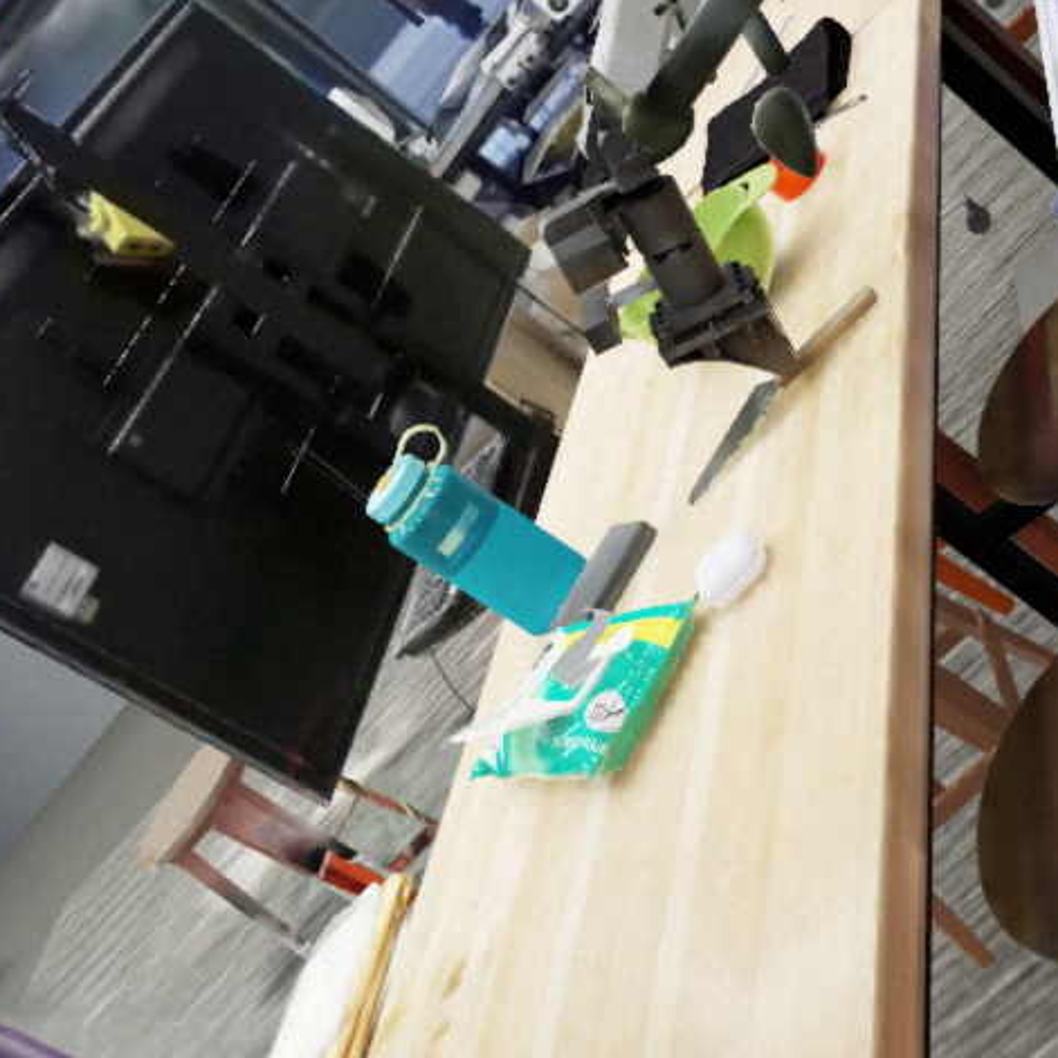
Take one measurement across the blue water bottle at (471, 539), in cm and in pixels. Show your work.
Real size ≈ 9.0 cm
Endpoints: (440, 576), (503, 503)
Size in pixels = √((503 − 440)² + (576 − 503)²) = 96 px
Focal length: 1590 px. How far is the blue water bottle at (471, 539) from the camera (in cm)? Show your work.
Depth = focal length × real size ÷ size in pixels = 1590 × 9.0 ÷ 96 = 149.1 cm
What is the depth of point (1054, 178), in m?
2.00
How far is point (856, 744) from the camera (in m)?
0.99
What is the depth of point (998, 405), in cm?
180.8
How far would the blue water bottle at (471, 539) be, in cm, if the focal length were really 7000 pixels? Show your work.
Depth = focal length × real size ÷ size in pixels = 7000 × 9.0 ÷ 96 = 656.2 cm
